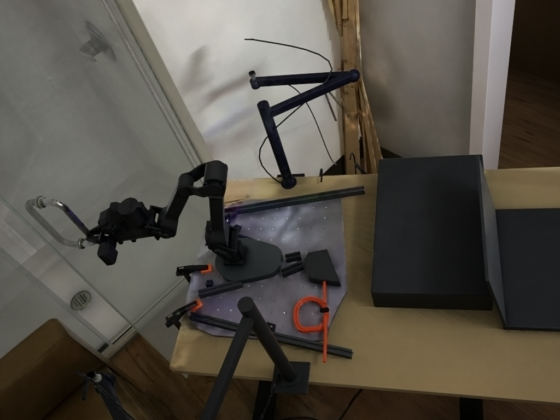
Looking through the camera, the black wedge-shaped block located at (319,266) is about 152cm away.
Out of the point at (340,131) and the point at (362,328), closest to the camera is the point at (362,328).
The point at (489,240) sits 127cm from the camera.
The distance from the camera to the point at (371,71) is 234cm.
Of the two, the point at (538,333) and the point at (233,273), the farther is the point at (233,273).
